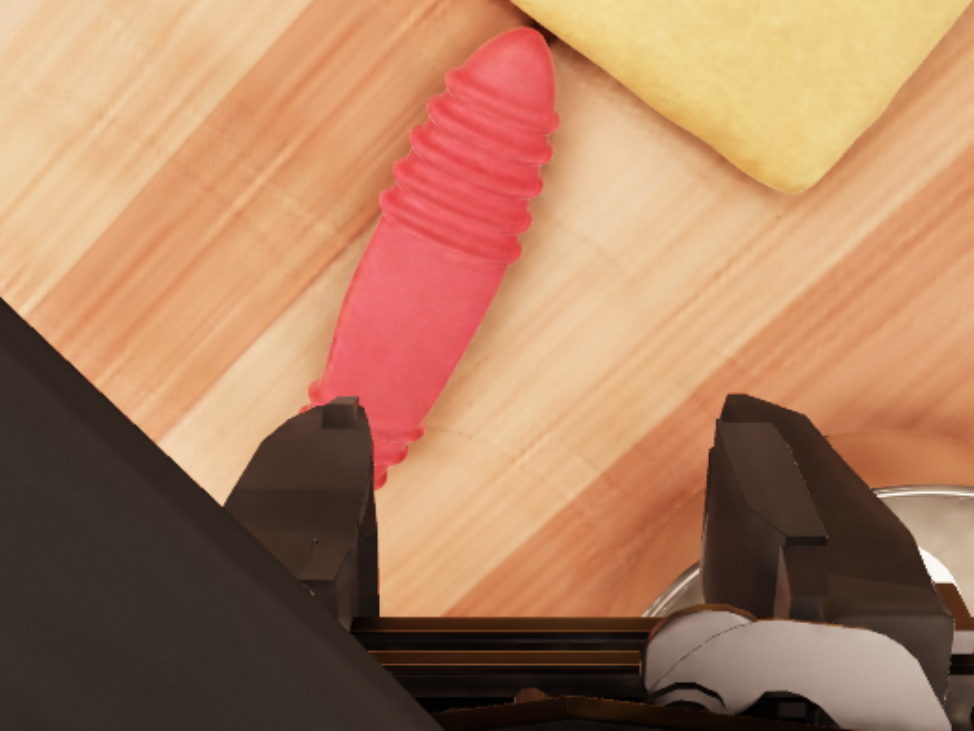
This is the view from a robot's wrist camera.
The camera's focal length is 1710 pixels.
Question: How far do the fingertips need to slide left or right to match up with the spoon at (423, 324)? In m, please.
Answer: 0.015 m to the left.

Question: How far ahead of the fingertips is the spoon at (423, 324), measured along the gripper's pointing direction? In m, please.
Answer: 0.051 m.

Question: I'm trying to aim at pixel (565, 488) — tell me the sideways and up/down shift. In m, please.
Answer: 0.009 m to the right, then 0.038 m down.

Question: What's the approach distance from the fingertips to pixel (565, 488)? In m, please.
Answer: 0.068 m.

